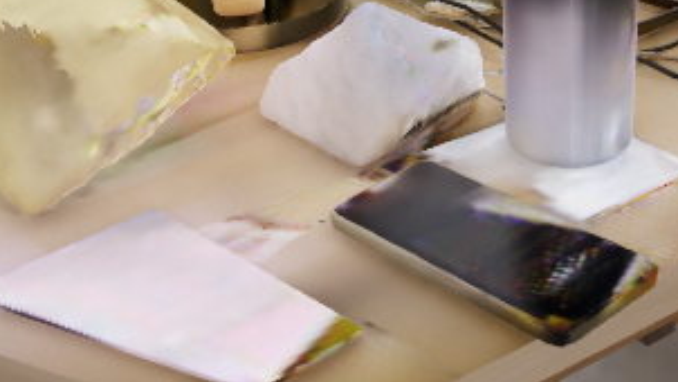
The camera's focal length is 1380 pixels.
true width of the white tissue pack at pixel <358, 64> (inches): 3
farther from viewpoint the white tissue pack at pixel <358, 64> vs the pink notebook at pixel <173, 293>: white tissue pack
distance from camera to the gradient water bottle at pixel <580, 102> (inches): 28
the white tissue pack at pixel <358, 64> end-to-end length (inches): 4
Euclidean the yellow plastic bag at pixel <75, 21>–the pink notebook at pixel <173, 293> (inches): 6
